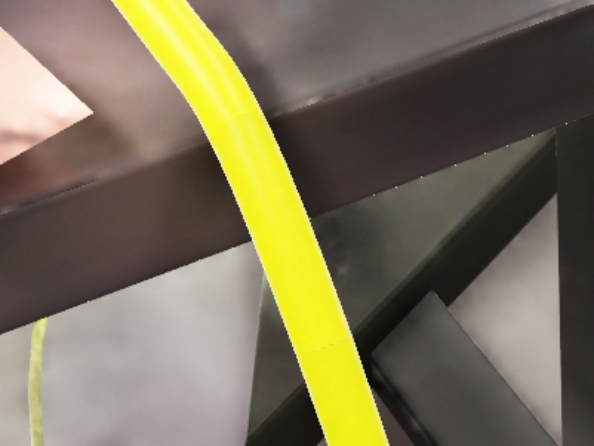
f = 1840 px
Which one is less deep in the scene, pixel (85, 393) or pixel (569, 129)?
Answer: Pixel (569, 129).
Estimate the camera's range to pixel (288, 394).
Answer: 1.20 m.
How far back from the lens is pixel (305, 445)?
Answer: 1.24 m.
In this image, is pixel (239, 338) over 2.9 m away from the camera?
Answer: No.
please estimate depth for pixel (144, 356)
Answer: 1.34 m.
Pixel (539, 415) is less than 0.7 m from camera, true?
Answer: No.
